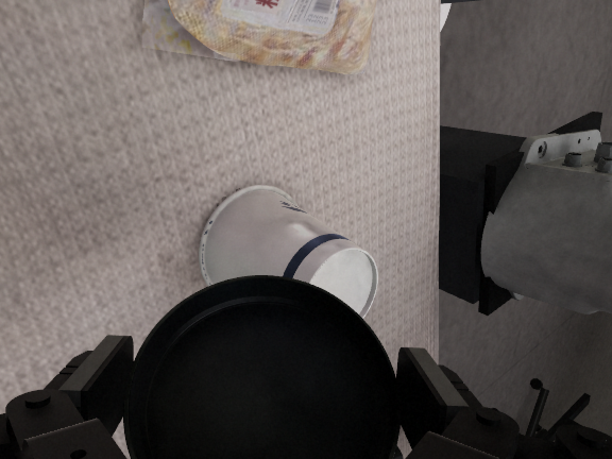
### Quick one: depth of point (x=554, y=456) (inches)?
4.0 in.

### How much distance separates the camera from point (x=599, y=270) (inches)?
16.6 in.

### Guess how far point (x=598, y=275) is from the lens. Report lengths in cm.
42.4 cm.

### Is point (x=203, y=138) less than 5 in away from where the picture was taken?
No.

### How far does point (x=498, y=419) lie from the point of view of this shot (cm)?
10.3 cm.

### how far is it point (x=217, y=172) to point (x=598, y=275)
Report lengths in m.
0.340 m.

